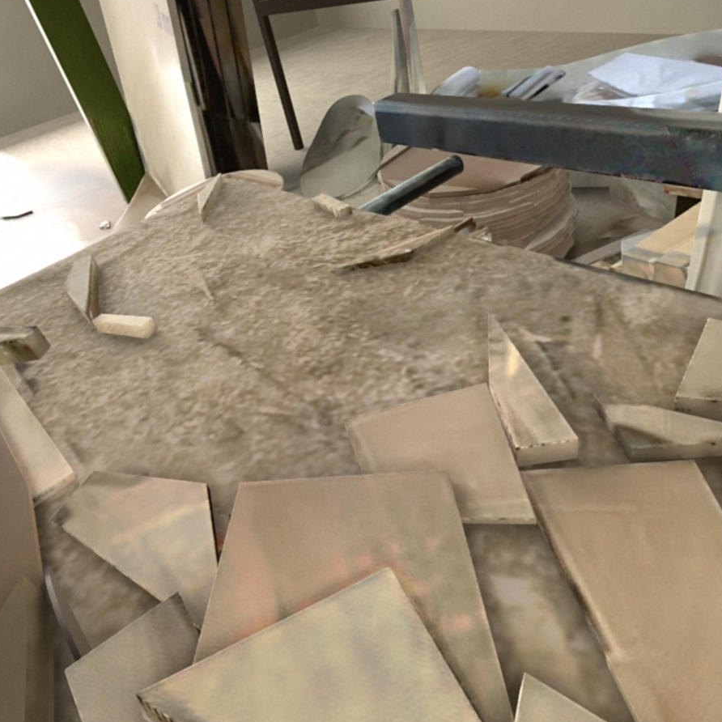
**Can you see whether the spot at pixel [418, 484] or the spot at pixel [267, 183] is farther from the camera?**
spot at pixel [267, 183]

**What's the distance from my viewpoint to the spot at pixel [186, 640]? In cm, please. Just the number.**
18.3

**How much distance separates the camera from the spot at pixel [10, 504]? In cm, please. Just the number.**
26.9

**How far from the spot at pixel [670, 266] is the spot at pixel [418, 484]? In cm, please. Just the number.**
72.4

